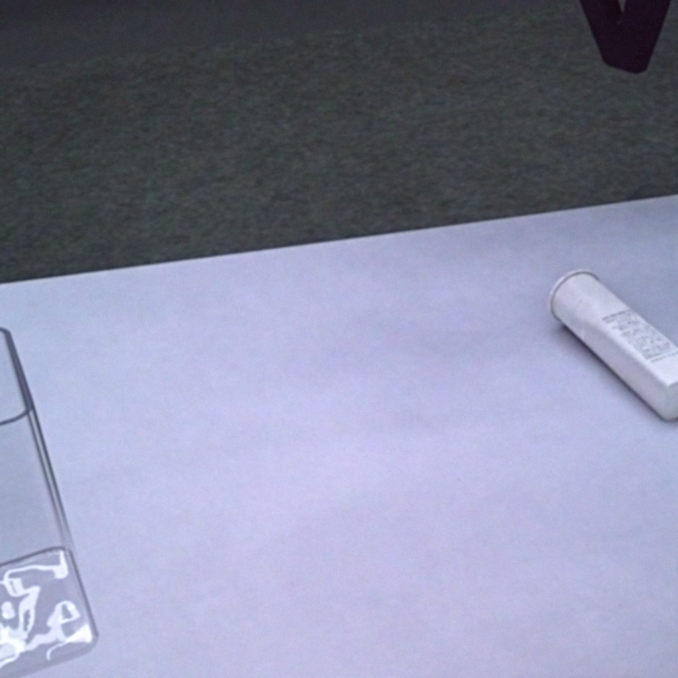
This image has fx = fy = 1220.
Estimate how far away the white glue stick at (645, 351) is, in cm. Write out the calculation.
Real span ~ 2.5 cm
Edges: (621, 377), (661, 334)
Span in pixels = sqrt((661 - 621)**2 + (377 - 334)**2) = 59 px
Distance from the camera = focal length * real span / span in pixels = 1220 * 2.5 / 59 = 51.7 cm
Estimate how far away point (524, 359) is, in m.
0.543
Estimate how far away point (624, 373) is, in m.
0.513
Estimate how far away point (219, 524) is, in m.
0.468
